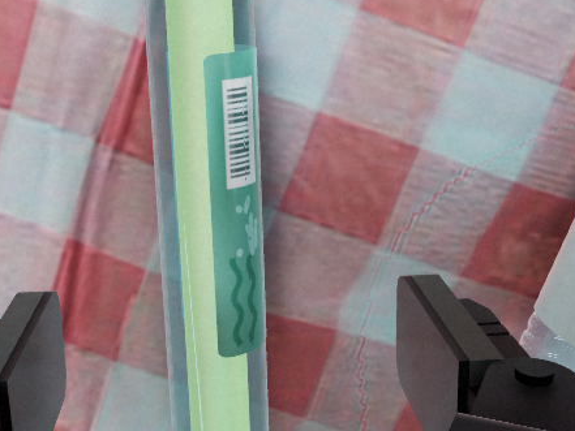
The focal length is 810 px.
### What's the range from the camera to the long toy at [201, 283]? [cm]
21.4 centimetres

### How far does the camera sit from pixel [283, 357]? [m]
0.256 metres

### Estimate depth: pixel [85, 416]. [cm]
25.5 centimetres

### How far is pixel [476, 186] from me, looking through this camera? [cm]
24.5 centimetres

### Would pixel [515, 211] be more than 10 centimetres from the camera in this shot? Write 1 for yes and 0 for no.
1

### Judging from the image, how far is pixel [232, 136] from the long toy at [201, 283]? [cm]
4.0 centimetres

